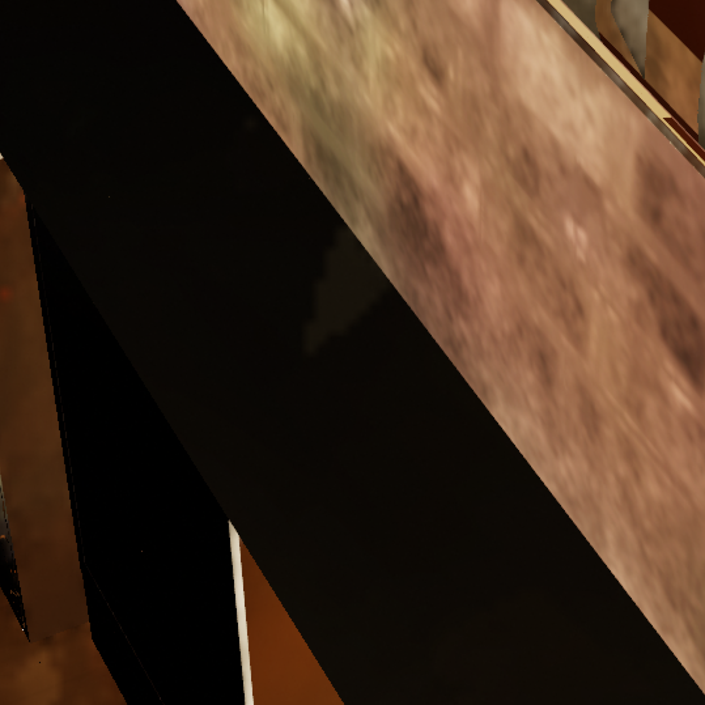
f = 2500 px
<question>Would you say the spot at (x=175, y=357) sits under 1.7 metres away from the camera?
1: No 2: Yes</question>
<answer>2</answer>
<question>Tell me the distance from the viewpoint to the spot at (x=130, y=526).
1: 1.41 metres 2: 2.19 metres 3: 0.90 metres 4: 0.58 metres</question>
<answer>2</answer>
<question>Tell me if the spot at (x=30, y=492) is nearer to the camera than 1.3 metres.
1: Yes 2: No</question>
<answer>2</answer>
<question>For the log: distance between the spot at (x=30, y=492) and the spot at (x=251, y=132)?
1: 2.63 metres 2: 0.54 metres 3: 1.20 metres</question>
<answer>3</answer>
<question>Distance, the spot at (x=175, y=357) to the spot at (x=441, y=406)?
1: 0.25 metres 2: 1.01 metres 3: 0.51 metres 4: 0.13 metres</question>
<answer>4</answer>
<question>Would you say the spot at (x=441, y=406) sits under 0.9 metres away from the camera?
1: Yes 2: No</question>
<answer>2</answer>
